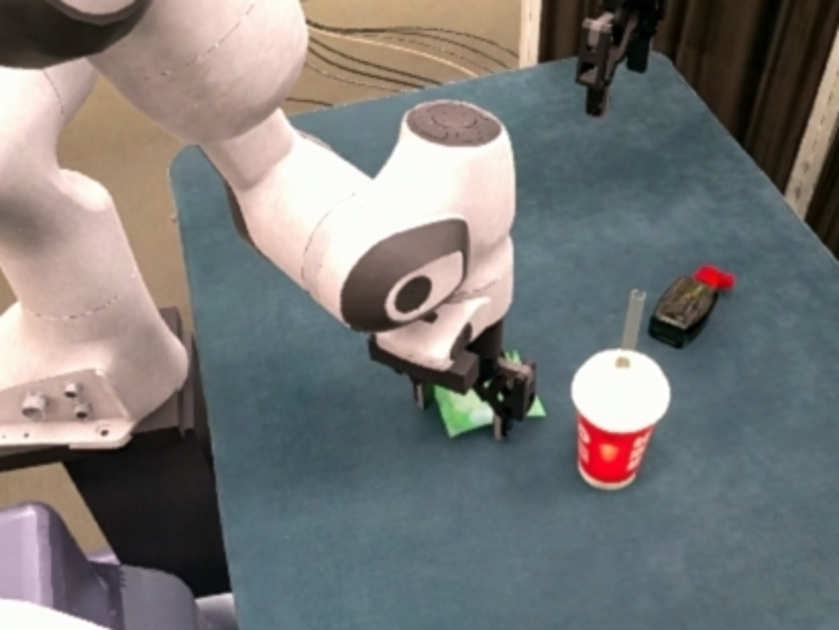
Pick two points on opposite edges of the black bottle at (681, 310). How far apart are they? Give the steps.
Real span ≈ 5.4 cm
Endpoints: (658, 299), (707, 324)
Apparent span = √((707 − 658)² + (324 − 299)²) = 55 px
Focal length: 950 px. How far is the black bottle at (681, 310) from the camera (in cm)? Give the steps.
Distance = focal length × real span ÷ apparent span = 950 × 5.4 ÷ 55 = 93.3 cm
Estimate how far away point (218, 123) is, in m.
0.493
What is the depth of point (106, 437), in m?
0.924
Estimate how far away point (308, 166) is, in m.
0.699
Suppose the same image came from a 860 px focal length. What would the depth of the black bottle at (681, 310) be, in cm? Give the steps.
Distance = focal length × real span ÷ apparent span = 860 × 5.4 ÷ 55 = 84.4 cm
